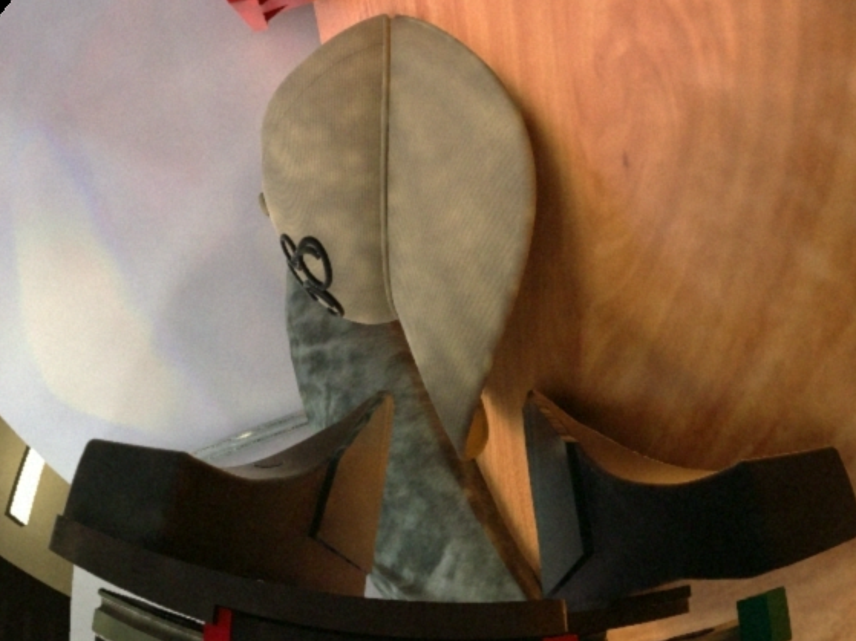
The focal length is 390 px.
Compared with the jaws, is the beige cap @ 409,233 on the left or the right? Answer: Left
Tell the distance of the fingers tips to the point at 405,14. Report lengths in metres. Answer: 0.160 metres
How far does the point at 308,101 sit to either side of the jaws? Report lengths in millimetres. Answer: 59 millimetres left
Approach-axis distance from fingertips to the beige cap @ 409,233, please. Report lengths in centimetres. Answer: 2.4 centimetres
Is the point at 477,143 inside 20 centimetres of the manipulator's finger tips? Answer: Yes
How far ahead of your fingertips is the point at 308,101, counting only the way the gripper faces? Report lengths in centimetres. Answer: 7.3 centimetres
